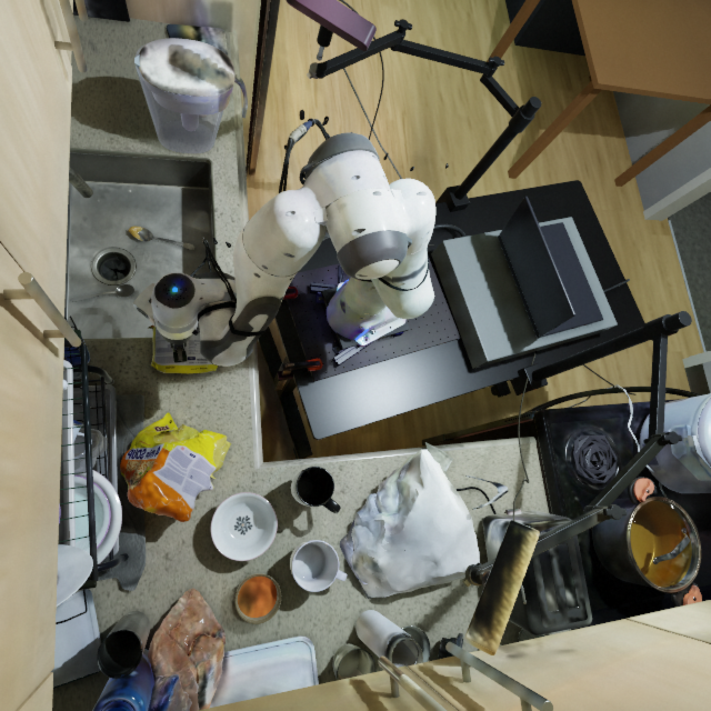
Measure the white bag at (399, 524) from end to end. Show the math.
Physical span ≈ 32.2 cm
Edge pixels: (340, 544), (464, 504)
Apparent span = sqrt((464 - 340)^2 + (544 - 504)^2) = 130 px
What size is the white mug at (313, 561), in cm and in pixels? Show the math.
Physical span ≈ 11.1 cm
Edge pixels: (304, 542), (325, 588)
Apparent span = sqrt((325 - 304)^2 + (588 - 542)^2) = 51 px
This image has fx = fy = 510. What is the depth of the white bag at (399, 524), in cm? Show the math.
Distance from the camera = focal length * physical span / apparent span = 510 * 32.2 / 130 = 126.3 cm
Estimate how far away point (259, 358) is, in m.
2.221
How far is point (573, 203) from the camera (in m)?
1.781
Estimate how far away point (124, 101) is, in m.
1.424
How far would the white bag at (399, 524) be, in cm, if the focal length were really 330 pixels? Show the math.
Distance from the camera = focal length * physical span / apparent span = 330 * 32.2 / 130 = 81.7 cm
